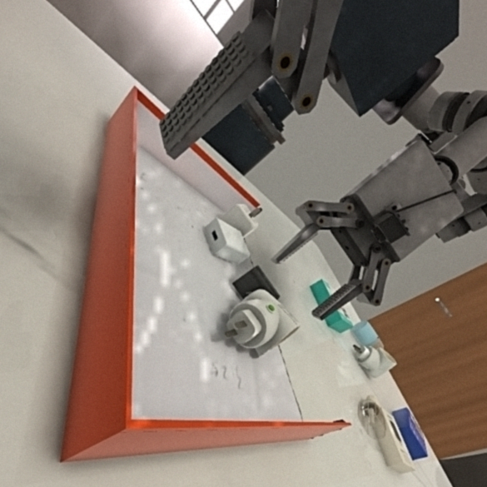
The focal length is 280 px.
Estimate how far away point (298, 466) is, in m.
0.235
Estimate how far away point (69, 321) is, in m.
0.148
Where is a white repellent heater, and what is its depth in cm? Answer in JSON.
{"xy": [373, 360], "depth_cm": 54.4}
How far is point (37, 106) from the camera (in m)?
0.218
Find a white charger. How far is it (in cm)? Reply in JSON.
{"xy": [226, 239], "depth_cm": 30.6}
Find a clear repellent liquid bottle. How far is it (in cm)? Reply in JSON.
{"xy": [375, 431], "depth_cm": 38.7}
